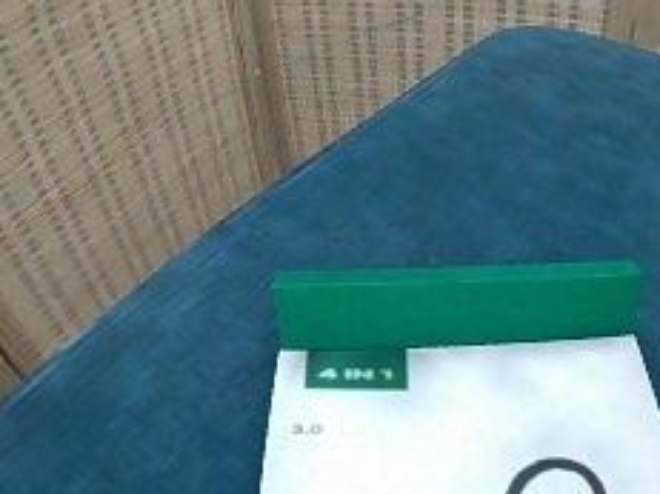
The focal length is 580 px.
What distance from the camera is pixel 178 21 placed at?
64.8 centimetres

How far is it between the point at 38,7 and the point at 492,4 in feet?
1.651

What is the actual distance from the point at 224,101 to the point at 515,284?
0.676 meters

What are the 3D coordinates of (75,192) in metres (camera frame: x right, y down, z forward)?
(-0.286, -0.057, 0.602)

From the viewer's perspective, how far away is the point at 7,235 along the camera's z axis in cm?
53.7

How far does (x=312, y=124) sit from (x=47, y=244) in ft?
1.385

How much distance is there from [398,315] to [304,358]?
0.031 m

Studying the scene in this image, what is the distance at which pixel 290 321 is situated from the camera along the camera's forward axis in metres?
0.168

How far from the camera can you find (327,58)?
755 mm

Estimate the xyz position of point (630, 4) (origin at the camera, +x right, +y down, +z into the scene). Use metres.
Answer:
(0.334, -0.279, 0.551)

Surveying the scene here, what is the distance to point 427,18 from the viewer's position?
0.665 m

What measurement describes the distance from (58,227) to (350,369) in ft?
1.742

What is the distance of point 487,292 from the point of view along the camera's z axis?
0.157 m

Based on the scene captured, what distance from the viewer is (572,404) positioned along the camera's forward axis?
0.145 meters

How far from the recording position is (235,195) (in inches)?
33.46

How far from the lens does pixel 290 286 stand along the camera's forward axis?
0.536ft

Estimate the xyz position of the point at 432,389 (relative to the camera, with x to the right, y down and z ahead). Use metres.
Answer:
(0.028, 0.040, 0.156)

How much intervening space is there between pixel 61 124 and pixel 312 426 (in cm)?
52.4
